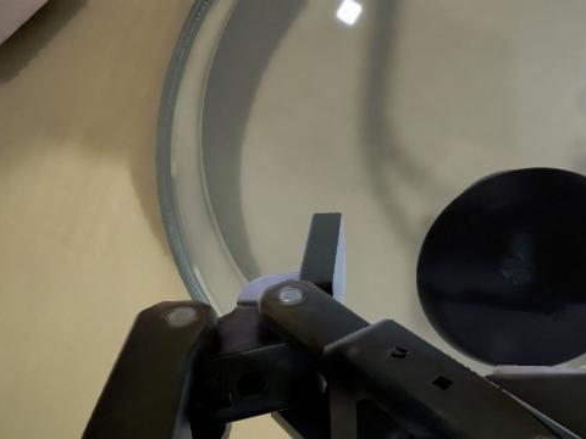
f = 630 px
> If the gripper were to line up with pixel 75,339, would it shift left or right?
Left, I think.
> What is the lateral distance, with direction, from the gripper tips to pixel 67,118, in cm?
Probably 13.9 cm left.
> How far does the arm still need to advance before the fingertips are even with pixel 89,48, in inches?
Around 2.1 in to go.
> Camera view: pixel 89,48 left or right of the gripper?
Pixel 89,48? left.
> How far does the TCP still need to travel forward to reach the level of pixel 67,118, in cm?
About 5.2 cm along the axis.
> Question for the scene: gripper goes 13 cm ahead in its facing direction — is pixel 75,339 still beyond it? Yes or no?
No.
